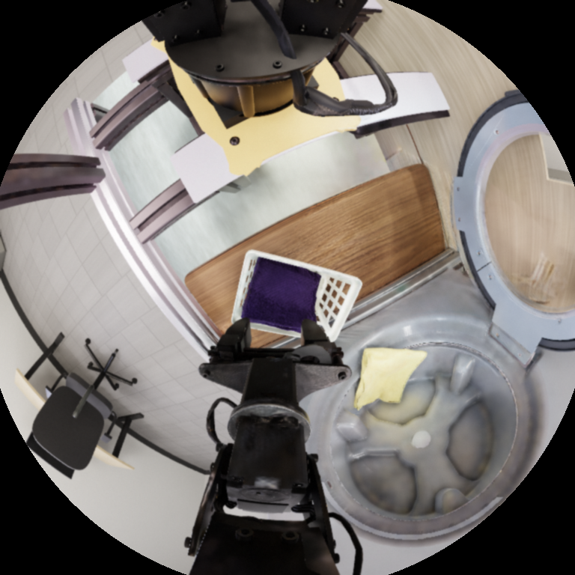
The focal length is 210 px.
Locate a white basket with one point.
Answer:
(338, 318)

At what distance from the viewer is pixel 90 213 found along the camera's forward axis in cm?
90.2

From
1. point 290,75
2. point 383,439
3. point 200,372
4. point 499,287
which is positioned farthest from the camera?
point 383,439

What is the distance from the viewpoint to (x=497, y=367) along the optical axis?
149 mm

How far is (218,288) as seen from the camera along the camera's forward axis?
306 mm

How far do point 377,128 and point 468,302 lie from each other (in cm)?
25.0

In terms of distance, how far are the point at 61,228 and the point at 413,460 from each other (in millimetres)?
2133

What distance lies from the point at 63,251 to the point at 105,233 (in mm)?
567

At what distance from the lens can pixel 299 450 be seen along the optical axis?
6.6 centimetres

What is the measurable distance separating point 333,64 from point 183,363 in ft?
6.043

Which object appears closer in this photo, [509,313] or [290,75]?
[290,75]

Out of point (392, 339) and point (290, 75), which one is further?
point (392, 339)

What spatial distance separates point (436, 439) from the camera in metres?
0.178

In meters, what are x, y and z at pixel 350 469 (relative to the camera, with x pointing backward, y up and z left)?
(-0.213, -0.262, -0.091)

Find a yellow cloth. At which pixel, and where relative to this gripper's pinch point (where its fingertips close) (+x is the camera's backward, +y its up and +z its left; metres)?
[393,377], offset (-0.085, -0.100, -0.172)

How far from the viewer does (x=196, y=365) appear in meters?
1.471

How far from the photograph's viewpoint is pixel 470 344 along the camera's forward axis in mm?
194

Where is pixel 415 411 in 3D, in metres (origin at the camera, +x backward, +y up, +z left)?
(-0.241, -0.191, -0.198)

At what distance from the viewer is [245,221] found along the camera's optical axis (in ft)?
1.287
